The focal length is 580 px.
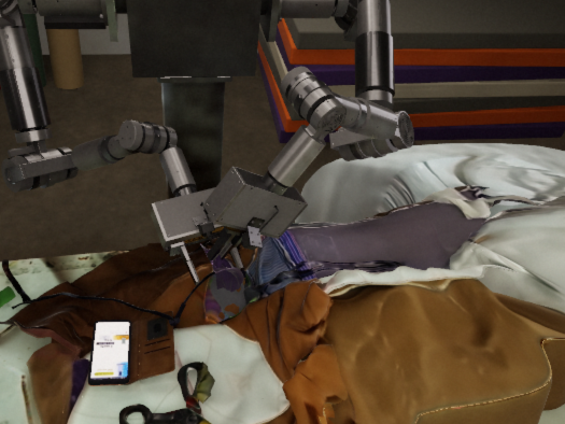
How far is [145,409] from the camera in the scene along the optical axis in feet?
3.506

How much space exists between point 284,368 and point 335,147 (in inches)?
17.63

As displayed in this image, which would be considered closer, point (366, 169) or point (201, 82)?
point (201, 82)

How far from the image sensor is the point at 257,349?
3.895 feet

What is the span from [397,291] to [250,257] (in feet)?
1.211

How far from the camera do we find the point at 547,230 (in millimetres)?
1255

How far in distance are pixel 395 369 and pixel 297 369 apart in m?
0.187

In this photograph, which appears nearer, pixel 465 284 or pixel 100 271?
pixel 465 284

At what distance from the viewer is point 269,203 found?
0.913 meters

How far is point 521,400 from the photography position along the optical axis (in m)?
1.062

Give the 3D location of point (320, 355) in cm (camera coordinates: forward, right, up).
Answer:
(105.1, 6.9, -26.4)

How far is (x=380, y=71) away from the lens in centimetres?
116.5

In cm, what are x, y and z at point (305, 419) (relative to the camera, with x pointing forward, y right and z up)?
(101.7, 4.0, -36.9)

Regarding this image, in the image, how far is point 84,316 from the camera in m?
1.243

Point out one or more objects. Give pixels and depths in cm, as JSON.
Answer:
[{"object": "black scissors", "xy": [189, 414], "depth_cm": 104.8}, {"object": "purple fabric scrap", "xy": [223, 272], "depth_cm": 105.0}, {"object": "smartphone", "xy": [125, 352], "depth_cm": 118.3}, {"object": "green cloth scrap", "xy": [5, 295], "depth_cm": 128.8}]

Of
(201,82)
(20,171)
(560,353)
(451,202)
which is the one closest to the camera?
(560,353)

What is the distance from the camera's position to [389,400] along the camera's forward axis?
104.6cm

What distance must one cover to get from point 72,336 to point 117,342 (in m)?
0.092
